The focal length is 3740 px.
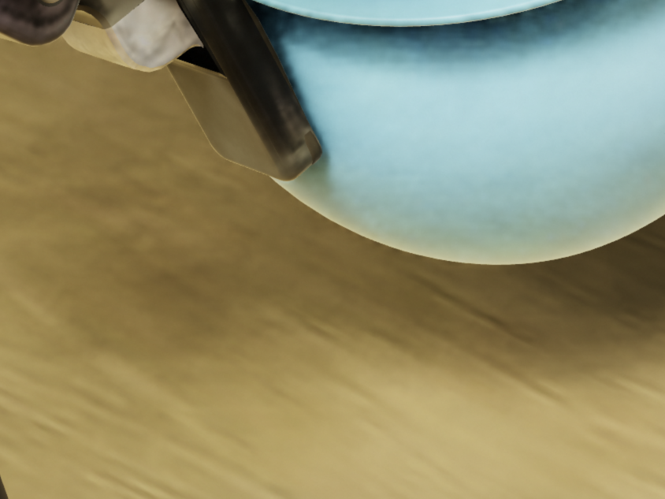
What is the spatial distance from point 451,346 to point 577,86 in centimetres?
9.9

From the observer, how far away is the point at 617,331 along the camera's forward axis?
61.3 cm

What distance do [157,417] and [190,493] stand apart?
1.8 cm

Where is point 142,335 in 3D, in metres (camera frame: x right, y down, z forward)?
(-0.032, 0.014, 0.628)

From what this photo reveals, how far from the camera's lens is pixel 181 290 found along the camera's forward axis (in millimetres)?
633

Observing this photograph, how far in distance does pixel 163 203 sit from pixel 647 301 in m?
0.088

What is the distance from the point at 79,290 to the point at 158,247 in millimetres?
16

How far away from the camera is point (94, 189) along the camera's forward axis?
25.68 inches

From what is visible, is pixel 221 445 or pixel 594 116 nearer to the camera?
pixel 594 116

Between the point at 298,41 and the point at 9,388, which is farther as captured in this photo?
the point at 9,388

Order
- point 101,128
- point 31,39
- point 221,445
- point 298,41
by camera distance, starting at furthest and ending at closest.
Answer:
point 101,128, point 221,445, point 298,41, point 31,39

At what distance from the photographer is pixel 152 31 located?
51.8cm

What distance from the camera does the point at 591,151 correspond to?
20.95 inches

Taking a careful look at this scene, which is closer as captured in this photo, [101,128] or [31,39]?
[31,39]

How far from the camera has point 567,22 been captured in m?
0.524

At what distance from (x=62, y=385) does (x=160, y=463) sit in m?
0.026

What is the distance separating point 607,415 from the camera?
1.973 ft

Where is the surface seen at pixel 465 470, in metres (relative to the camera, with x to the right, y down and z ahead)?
(0.021, 0.035, 0.598)

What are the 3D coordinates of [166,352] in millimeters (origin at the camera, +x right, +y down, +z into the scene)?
(-28, 17, 624)

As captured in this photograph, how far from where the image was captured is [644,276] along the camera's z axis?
0.620 m

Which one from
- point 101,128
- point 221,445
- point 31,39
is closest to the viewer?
point 31,39

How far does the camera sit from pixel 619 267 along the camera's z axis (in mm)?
622
